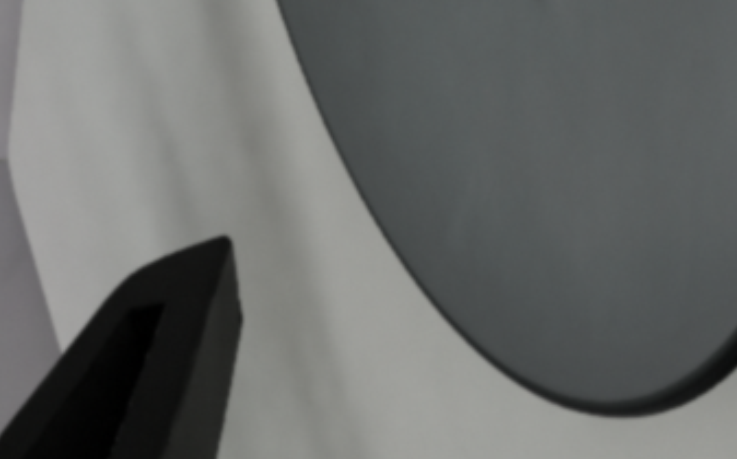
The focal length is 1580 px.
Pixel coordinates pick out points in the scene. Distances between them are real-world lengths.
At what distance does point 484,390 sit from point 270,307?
0.170 metres

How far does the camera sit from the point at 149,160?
631 millimetres

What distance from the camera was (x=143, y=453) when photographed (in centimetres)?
10.1

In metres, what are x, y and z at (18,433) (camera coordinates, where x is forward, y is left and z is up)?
(0.104, 0.023, -0.013)

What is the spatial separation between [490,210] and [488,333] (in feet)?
0.075

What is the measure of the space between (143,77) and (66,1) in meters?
0.130

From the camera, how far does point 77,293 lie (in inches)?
35.76

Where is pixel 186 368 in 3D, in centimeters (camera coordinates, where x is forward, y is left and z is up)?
(11.0, 1.3, -1.0)

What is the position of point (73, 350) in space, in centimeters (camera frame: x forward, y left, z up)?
(11.3, 2.1, -0.9)

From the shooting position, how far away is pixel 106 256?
30.92 inches

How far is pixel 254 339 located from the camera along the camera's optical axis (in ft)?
1.772

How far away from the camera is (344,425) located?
46.2 centimetres

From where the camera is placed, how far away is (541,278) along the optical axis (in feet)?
0.900

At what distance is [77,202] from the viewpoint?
32.56 inches

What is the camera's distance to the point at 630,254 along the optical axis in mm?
245

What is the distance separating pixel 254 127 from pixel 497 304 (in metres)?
0.202
